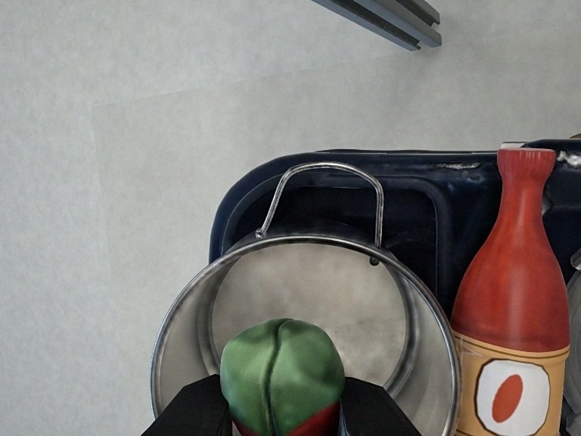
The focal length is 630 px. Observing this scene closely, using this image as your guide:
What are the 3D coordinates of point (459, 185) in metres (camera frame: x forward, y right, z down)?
(0.218, 0.058, -0.011)

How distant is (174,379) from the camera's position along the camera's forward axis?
21.3 centimetres

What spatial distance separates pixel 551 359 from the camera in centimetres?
18.4

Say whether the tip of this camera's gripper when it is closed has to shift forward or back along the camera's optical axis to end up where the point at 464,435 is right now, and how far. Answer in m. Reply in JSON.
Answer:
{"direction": "forward", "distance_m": 0.022}

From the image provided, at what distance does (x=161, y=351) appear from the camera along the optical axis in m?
0.192

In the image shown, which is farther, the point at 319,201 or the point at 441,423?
the point at 319,201

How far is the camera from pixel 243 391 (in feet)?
0.491

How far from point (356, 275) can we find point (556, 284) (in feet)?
0.281

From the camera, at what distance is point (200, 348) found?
25.6 centimetres

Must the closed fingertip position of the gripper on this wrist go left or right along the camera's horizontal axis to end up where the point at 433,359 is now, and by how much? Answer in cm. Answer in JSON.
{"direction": "right", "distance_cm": 5.1}

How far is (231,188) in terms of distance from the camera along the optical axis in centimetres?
26.2

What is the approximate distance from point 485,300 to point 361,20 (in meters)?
0.419

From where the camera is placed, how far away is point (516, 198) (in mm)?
189

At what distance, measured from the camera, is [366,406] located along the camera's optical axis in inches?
5.93

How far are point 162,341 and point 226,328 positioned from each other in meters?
0.070

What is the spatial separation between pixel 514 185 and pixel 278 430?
0.100 m

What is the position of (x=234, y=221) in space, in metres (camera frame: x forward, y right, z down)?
(0.253, -0.023, 0.001)

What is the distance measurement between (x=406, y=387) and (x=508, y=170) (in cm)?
10.2

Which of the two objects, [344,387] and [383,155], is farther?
[383,155]

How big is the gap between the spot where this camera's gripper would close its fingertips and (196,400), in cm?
2.8

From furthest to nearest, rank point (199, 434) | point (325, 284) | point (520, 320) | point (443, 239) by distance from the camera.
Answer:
point (325, 284)
point (443, 239)
point (520, 320)
point (199, 434)

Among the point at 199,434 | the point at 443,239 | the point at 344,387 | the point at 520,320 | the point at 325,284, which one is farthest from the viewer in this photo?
the point at 325,284

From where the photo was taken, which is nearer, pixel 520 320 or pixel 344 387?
pixel 344 387

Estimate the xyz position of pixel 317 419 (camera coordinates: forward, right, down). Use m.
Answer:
(0.152, 0.006, 0.048)

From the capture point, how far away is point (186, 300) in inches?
7.49

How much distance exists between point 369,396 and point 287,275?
104 mm

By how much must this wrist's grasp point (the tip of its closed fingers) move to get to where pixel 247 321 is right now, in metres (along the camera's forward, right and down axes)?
(0.089, -0.016, -0.010)
